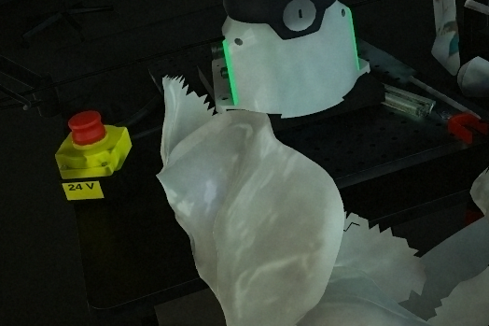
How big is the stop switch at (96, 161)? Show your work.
Physical size ≈ 10.1 cm
Edge pixels: (94, 111), (99, 201)
Size in pixels = √((99 − 94)² + (201 − 111)²) = 90 px
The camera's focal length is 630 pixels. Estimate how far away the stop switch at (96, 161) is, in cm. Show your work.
Distance = focal length × physical size / size in pixels = 630 × 10.1 / 90 = 70.7 cm
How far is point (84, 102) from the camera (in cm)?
95.9
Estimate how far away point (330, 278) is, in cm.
30.8
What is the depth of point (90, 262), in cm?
62.0
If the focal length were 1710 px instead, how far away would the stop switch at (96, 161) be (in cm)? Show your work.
Distance = focal length × physical size / size in pixels = 1710 × 10.1 / 90 = 191.9 cm
